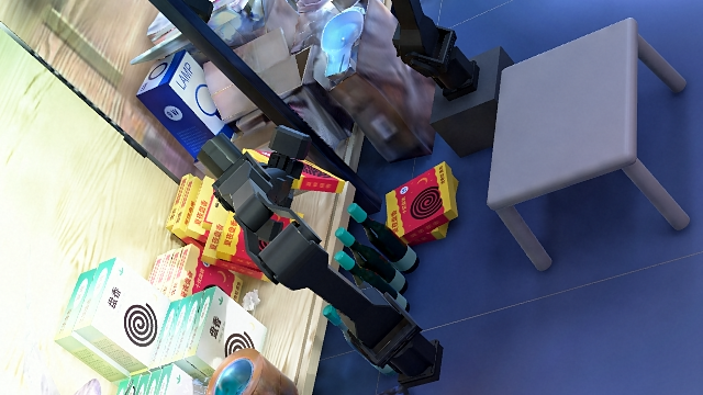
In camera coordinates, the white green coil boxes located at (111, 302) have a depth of 6.6 ft.
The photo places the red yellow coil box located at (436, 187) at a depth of 7.2 ft.
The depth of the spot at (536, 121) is 6.3 ft.
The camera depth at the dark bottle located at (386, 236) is 7.0 ft.
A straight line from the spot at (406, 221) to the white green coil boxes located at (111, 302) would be 1.8 ft long.
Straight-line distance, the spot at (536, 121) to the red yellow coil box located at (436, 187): 1.1 ft.
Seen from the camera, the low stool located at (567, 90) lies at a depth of 6.3 ft.
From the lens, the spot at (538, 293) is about 6.4 ft away.
